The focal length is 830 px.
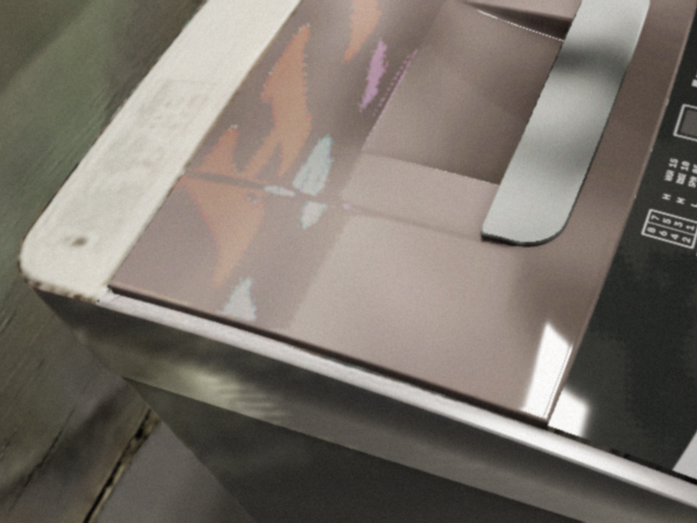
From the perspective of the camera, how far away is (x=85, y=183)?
550mm

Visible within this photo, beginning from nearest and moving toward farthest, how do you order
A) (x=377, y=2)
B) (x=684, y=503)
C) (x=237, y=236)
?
(x=684, y=503) → (x=237, y=236) → (x=377, y=2)

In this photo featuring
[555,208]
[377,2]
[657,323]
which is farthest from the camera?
[377,2]

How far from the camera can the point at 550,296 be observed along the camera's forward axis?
423mm

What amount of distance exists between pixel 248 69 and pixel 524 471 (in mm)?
327

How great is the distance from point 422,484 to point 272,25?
0.335 meters

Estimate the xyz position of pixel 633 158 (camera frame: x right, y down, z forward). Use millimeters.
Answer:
(159, -57, 467)

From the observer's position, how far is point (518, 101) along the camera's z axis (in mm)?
530

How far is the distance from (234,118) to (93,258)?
5.08 inches

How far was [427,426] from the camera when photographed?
0.417 meters

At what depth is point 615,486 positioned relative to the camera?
14.94 inches

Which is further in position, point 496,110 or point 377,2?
point 377,2

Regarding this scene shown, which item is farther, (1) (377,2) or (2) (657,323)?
(1) (377,2)

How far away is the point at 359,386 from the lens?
1.358 feet

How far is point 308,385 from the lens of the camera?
17.36 inches

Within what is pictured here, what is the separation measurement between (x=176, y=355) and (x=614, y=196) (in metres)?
0.266

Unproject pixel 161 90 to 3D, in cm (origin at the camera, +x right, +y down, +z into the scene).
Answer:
(-13.3, -12.1, 58.9)

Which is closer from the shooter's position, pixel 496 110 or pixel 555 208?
pixel 555 208

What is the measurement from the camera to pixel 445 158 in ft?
1.652

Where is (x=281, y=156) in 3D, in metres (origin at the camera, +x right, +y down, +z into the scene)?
(-0.041, -0.065, 0.512)

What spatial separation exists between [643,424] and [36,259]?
0.366 metres

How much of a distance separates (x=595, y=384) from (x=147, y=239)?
0.883 feet

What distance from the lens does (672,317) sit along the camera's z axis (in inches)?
16.14
